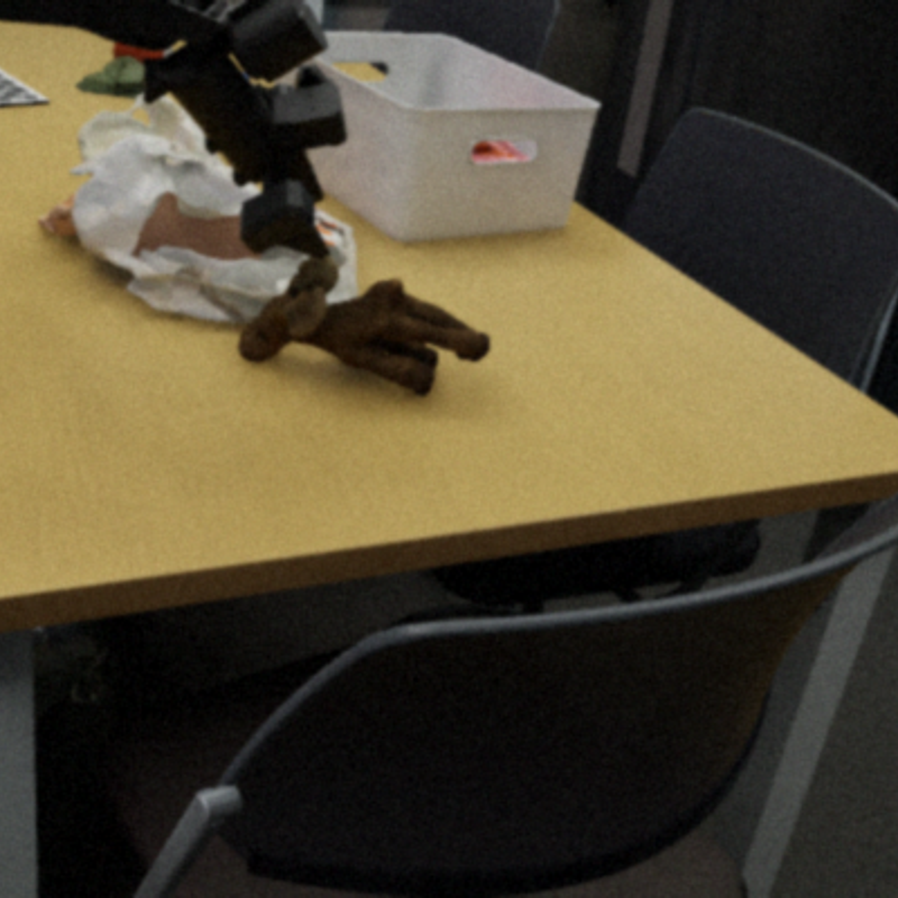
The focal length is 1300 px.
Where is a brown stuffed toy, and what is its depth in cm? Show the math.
Location: (344, 337)
Edge pixels: (267, 304), (489, 349)
Size in pixels = √((489 − 267)² + (349 − 304)²) = 227 px
Real size ≈ 21.1 cm
Depth = focal length × real size ÷ size in pixels = 1300 × 21.1 ÷ 227 = 120.8 cm
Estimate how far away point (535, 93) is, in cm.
173.3
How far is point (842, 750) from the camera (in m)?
2.42
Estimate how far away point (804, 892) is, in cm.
209.6
